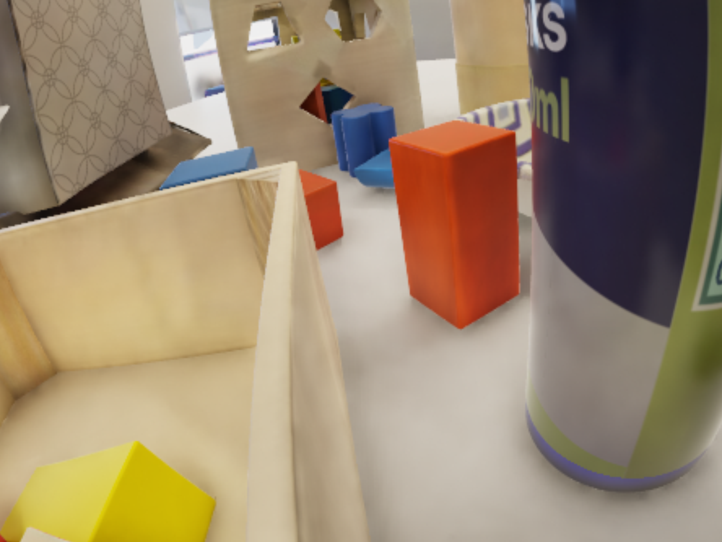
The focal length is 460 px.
From the lens, the red block @ (457, 253) is about 5.2 inches away.
From the lens, the wooden shape sorter box @ (252, 85) is about 11.1 inches away.
From the lens, the spot at pixel (413, 57) is about 11.8 inches away.
